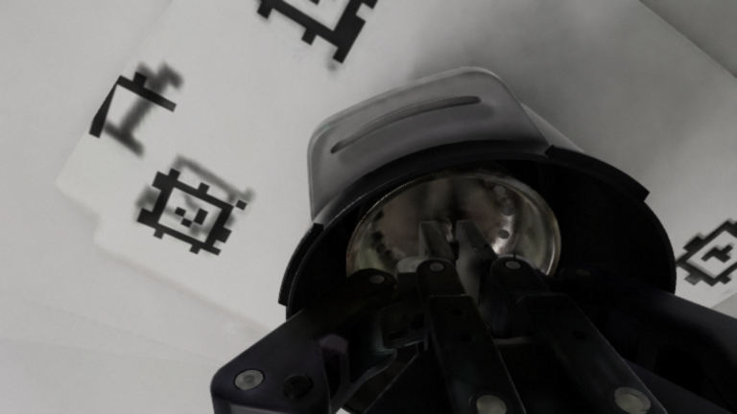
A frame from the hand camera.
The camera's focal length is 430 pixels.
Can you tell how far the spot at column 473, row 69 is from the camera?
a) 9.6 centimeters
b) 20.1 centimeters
a) 9.6 centimeters

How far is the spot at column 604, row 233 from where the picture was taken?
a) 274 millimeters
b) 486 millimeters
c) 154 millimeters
c) 154 millimeters

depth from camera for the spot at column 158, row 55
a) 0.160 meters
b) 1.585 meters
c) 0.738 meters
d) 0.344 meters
a) 0.160 meters

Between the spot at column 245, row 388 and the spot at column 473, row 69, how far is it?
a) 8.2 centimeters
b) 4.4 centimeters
a) 8.2 centimeters

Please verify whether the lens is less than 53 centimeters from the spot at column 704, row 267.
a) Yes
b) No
a) Yes

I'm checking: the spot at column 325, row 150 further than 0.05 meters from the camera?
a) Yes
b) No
a) Yes

